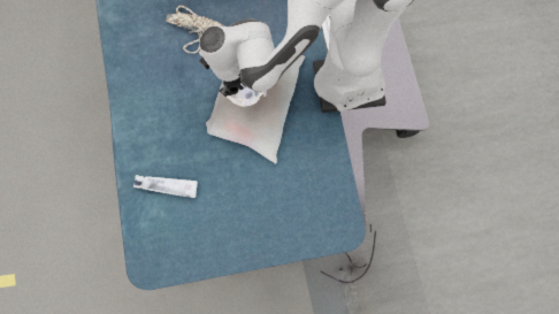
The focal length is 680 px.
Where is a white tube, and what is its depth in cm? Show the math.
Position in the image: (152, 185)
Opposite edges: (141, 183), (196, 189)
Span in the image = √((196 - 141)² + (189 - 183)²) = 55 px
Physical span ≈ 15.8 cm
Depth = focal length · physical span / span in the image = 680 · 15.8 / 55 = 195.3 cm
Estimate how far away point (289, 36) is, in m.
1.575
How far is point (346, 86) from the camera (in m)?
2.028
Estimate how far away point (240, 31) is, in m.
1.674
